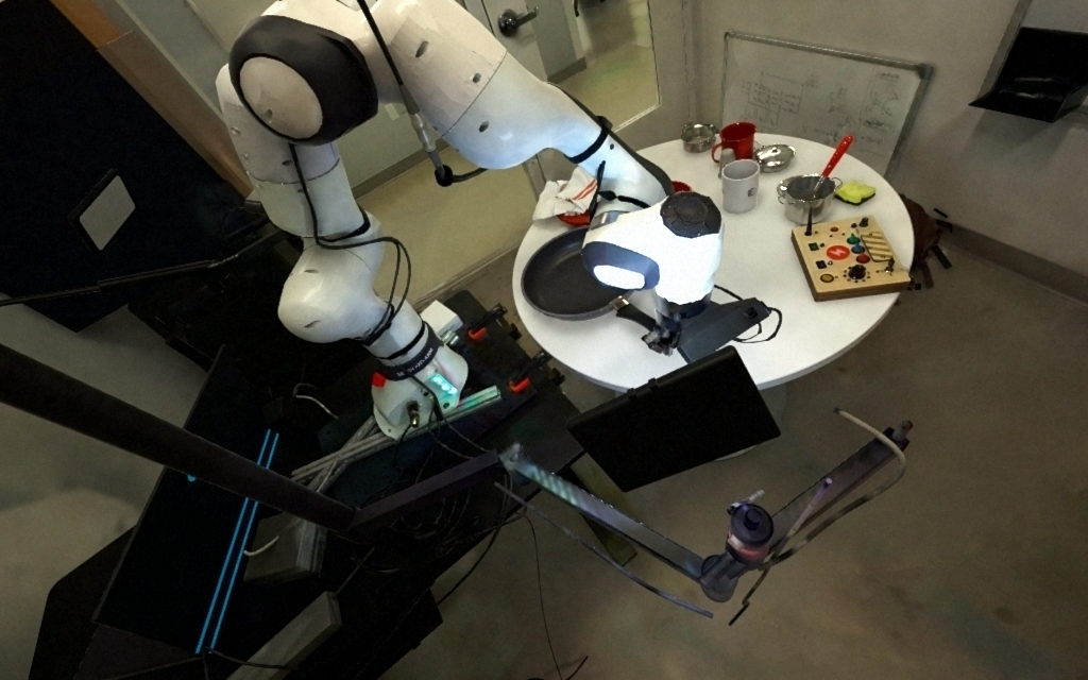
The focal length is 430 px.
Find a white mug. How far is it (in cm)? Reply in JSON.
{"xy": [734, 187], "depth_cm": 100.2}
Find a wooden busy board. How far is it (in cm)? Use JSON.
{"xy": [869, 269], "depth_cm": 81.4}
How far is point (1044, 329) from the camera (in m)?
1.355
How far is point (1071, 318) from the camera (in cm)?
135.1
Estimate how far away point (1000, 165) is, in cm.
135.1
